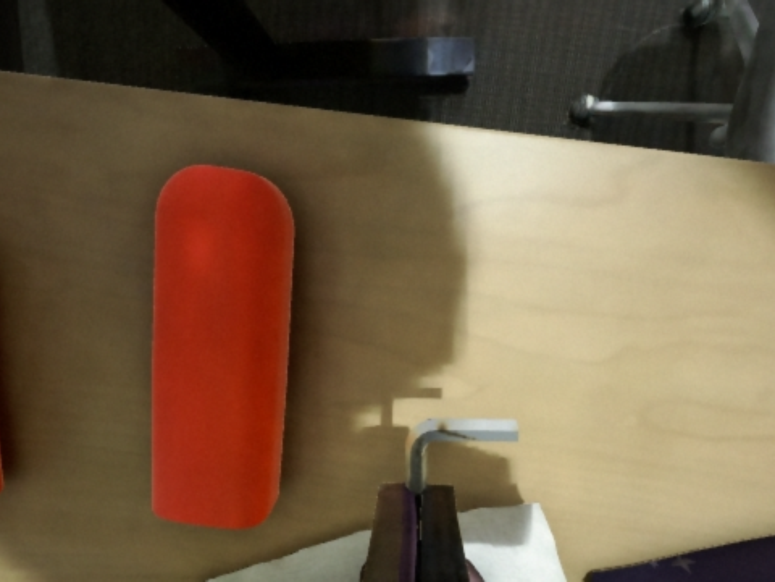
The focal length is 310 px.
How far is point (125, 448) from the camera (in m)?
0.121
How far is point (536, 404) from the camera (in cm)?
11.5
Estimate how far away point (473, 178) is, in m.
0.103
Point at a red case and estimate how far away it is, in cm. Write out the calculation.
Location: (201, 400)
Opposite edges: (217, 526), (226, 168)
Size in pixels = sqrt((226 - 217)^2 + (526 - 168)^2) = 358 px
True size: about 11.4 cm
Depth = focal length * true size / size in pixels = 310 * 11.4 / 358 = 9.9 cm
